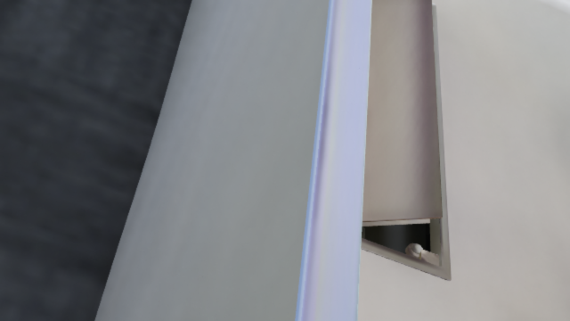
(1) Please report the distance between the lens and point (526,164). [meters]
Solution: 1.16
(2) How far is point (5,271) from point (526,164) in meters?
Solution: 0.94
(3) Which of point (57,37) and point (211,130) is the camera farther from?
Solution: point (57,37)
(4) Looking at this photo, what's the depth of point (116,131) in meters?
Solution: 2.03
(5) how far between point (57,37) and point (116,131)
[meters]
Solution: 0.29
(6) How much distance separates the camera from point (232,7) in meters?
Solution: 1.37
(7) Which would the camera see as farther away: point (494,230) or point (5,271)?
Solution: point (5,271)
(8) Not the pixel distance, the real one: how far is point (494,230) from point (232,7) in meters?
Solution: 0.52
